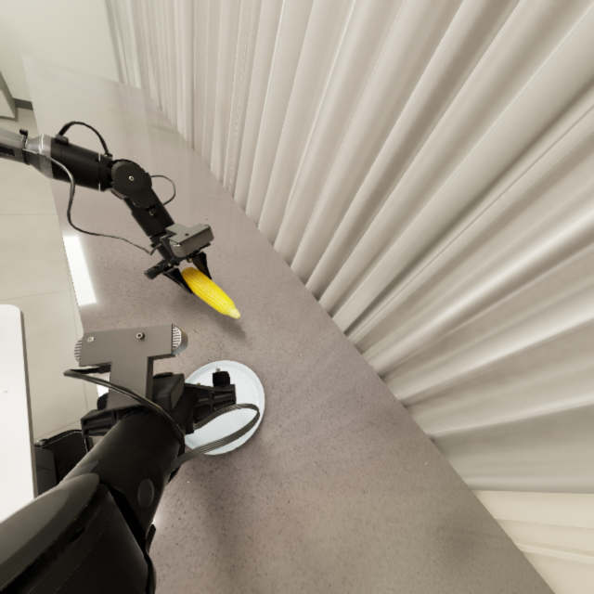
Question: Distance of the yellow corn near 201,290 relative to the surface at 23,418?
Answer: ~15.6 inches

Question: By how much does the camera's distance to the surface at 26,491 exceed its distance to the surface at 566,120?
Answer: ~2.6 inches

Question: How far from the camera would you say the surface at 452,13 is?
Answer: ~14.5 inches

